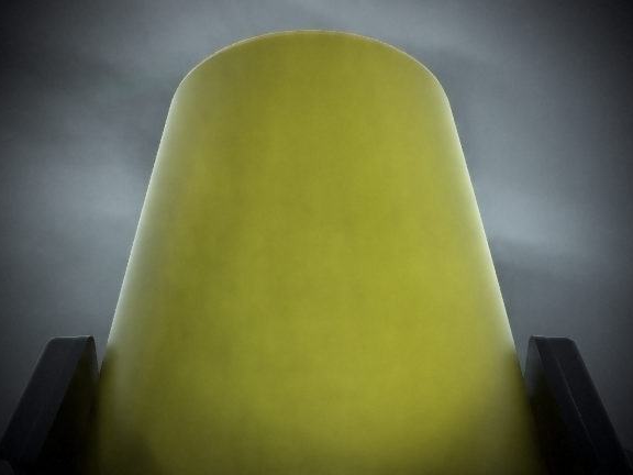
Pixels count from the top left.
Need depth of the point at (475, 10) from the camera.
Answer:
roughly 202 millimetres
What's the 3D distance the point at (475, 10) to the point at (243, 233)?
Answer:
roughly 99 millimetres
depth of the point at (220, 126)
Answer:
roughly 147 millimetres
